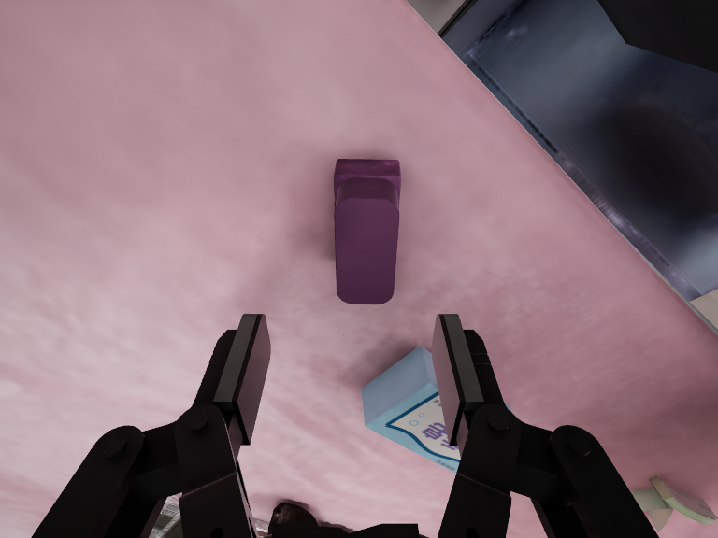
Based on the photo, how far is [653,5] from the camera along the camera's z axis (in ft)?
1.138

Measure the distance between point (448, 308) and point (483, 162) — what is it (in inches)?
3.82

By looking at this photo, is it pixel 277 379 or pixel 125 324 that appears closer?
pixel 125 324

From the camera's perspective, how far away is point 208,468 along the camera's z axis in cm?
9.6

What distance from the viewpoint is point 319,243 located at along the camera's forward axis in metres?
0.234

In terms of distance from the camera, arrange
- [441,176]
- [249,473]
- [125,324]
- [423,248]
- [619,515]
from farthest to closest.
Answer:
[249,473]
[125,324]
[423,248]
[441,176]
[619,515]

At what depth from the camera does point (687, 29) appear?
32.9cm

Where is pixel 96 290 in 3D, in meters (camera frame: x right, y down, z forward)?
(-0.165, 0.014, 0.259)

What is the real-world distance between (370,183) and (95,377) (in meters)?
0.268

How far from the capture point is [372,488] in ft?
1.318

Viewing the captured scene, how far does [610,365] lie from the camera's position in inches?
11.38

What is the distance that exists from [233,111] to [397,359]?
189 mm

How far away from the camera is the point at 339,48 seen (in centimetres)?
17.5

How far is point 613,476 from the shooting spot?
3.74 inches

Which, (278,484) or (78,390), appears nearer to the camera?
(78,390)

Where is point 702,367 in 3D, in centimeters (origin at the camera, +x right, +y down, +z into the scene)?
(23.9, 6.9, 28.8)

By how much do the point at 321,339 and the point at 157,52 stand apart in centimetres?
18.5
